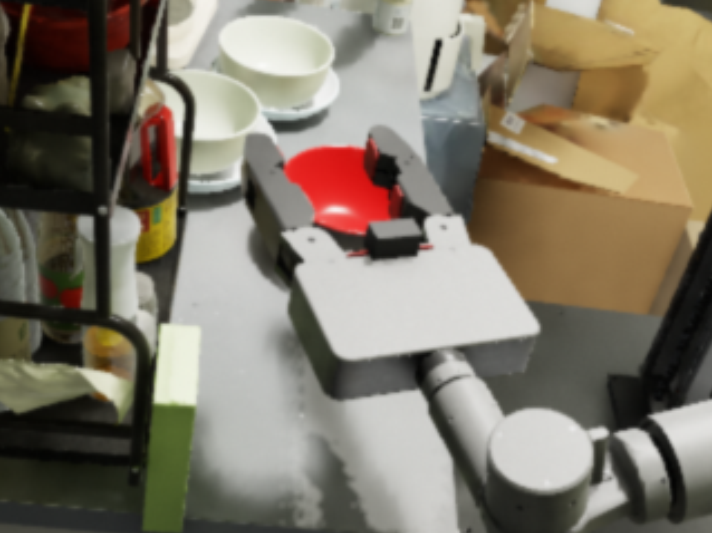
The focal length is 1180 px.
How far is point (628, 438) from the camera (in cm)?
76.6
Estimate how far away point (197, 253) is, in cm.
130.0
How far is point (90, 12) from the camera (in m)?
0.739
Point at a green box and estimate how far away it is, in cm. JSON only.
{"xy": [166, 427], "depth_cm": 92.2}
